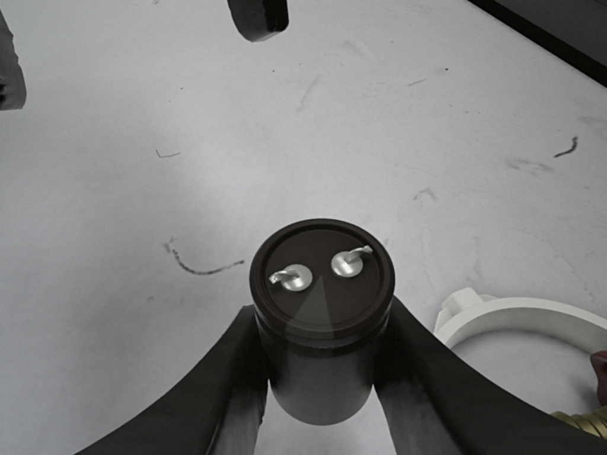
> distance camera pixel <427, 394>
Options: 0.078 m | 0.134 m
0.078 m
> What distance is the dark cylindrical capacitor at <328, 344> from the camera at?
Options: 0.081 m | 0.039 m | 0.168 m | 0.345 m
0.081 m
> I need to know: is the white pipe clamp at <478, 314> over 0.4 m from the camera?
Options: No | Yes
No
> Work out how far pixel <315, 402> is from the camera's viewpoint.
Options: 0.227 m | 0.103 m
0.103 m
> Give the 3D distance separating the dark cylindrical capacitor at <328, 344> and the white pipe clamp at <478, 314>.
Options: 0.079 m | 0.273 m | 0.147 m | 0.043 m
0.147 m
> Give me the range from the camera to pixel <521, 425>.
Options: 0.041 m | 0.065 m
0.065 m
